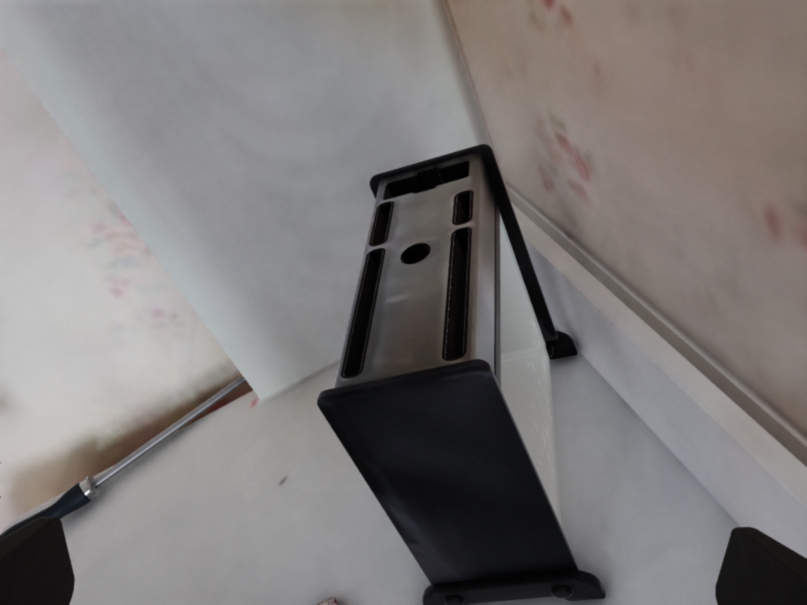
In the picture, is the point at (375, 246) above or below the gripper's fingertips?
above
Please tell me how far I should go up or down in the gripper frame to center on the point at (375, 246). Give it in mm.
down 77 millimeters
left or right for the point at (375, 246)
left
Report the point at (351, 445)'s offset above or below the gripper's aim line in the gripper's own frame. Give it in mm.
down 146 millimeters
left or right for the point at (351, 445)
left
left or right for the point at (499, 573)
right
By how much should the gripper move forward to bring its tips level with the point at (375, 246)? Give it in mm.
324 millimeters
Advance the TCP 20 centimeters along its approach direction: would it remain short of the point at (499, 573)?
yes
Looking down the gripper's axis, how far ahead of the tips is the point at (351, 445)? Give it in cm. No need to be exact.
22 centimeters
